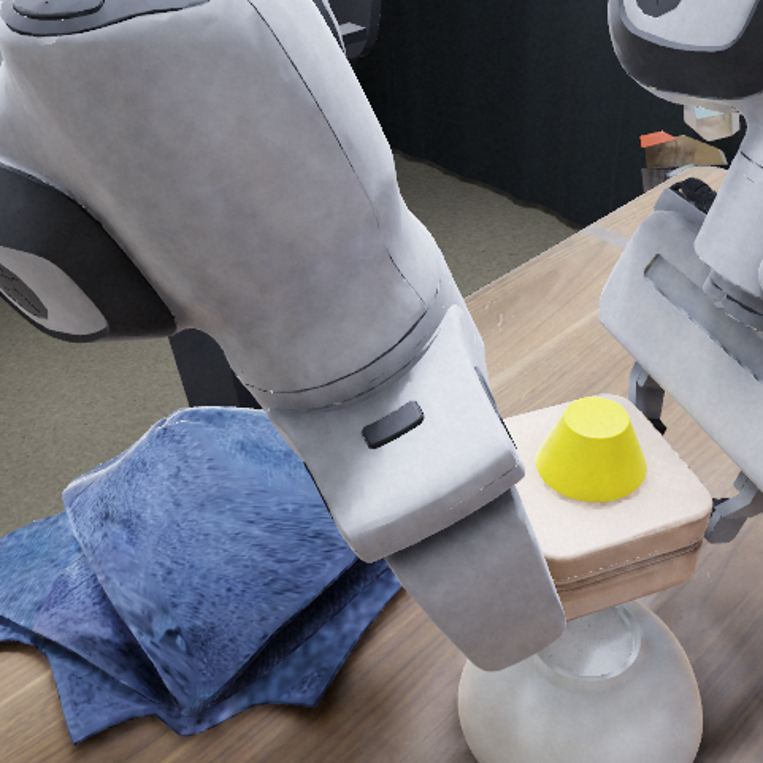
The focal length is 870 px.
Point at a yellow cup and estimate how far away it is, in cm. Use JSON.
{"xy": [586, 459], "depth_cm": 39.8}
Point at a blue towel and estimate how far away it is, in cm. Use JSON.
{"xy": [224, 622], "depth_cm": 52.8}
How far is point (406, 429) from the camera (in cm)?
28.6
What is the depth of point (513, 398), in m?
0.723
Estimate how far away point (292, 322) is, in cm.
27.6
